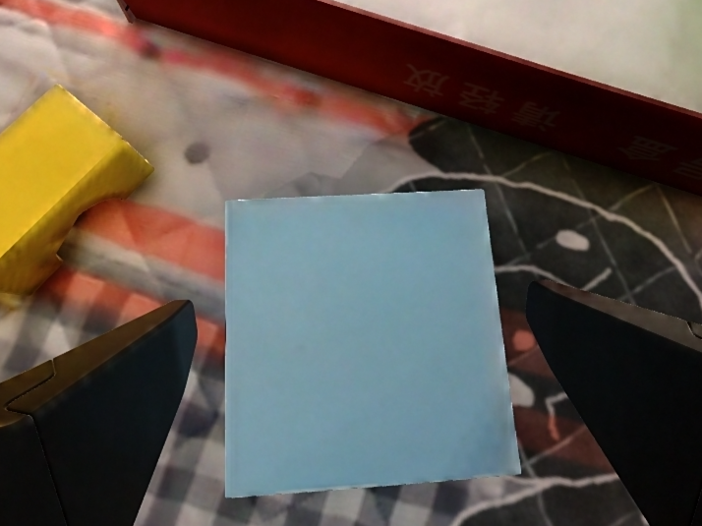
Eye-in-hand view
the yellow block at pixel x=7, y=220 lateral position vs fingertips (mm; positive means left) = 100
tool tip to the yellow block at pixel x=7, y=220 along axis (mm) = 31
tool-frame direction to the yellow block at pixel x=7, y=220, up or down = up
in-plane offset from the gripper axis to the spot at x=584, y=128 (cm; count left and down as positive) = -8, -4
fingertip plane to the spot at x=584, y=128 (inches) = 2
